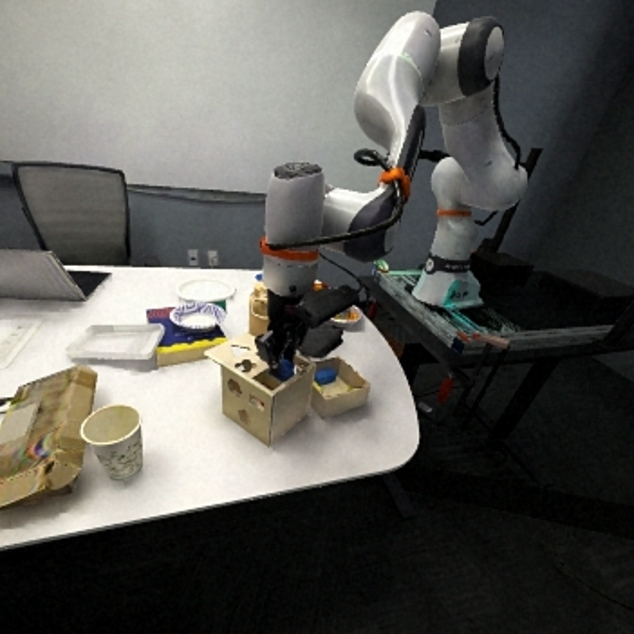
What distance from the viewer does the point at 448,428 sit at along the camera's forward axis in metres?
1.795

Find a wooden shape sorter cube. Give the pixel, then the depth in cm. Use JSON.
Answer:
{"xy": [248, 383], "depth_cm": 59.7}

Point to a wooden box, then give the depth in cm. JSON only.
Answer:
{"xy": [349, 400], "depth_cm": 74.7}

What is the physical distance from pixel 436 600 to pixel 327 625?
0.390 metres

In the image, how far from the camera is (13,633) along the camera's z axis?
0.776 m

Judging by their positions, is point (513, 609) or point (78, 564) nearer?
point (78, 564)

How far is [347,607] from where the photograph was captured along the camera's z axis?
0.970 meters

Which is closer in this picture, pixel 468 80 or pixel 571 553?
pixel 468 80

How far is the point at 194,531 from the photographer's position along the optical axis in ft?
3.610

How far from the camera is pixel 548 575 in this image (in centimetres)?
117.0

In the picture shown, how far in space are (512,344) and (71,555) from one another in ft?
5.085

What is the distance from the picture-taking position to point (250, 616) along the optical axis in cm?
90.4

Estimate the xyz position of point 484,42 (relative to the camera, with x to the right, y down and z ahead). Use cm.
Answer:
(26.8, -43.7, 61.4)

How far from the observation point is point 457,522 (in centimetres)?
130.2

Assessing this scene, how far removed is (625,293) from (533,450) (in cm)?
93.7

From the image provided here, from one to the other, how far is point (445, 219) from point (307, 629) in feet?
4.247

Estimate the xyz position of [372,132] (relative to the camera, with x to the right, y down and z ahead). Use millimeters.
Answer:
(89, -303, 608)

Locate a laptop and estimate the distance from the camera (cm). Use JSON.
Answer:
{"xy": [38, 271], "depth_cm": 91.1}

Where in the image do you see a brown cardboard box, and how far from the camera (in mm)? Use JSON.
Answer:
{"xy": [22, 445], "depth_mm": 484}

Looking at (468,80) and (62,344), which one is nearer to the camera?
(468,80)

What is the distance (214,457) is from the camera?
59.0cm
